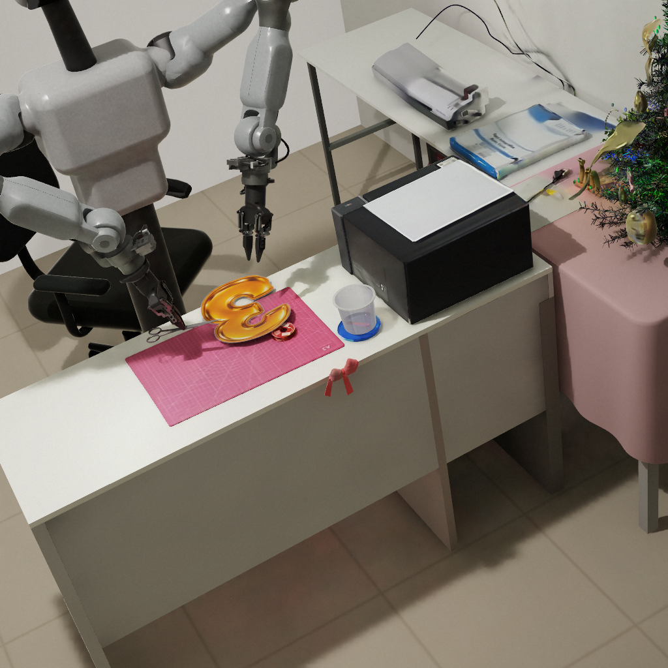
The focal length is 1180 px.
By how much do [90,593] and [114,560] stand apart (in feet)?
0.322

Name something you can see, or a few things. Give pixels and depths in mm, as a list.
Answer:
- white machine (461,102): 3512 mm
- white blue paper pack (504,153): 3315 mm
- pink cutting mat (220,372): 2760 mm
- black printer (405,279): 2699 mm
- clear plastic tub (357,307): 2831 mm

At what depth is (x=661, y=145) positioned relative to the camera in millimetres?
2736

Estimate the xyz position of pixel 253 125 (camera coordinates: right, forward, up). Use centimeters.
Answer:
(-18.5, 271.5, 47.9)

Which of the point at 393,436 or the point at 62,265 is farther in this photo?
the point at 62,265

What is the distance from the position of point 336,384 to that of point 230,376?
249 millimetres

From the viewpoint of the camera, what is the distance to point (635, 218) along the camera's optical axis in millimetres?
2698

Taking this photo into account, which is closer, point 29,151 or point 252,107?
point 252,107

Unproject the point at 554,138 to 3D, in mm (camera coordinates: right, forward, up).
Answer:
(624, 3338, 552)

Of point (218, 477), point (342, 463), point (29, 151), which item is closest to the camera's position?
point (218, 477)

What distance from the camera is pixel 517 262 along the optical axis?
2.847m

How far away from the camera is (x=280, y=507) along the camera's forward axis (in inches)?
111.09

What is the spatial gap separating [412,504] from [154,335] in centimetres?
99.0

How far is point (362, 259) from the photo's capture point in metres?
2.877

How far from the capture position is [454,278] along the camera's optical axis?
276.8cm

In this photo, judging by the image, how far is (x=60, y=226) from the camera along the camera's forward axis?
2.527 m

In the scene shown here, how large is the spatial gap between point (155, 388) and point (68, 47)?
80.4 centimetres

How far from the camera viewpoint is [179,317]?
2755 mm
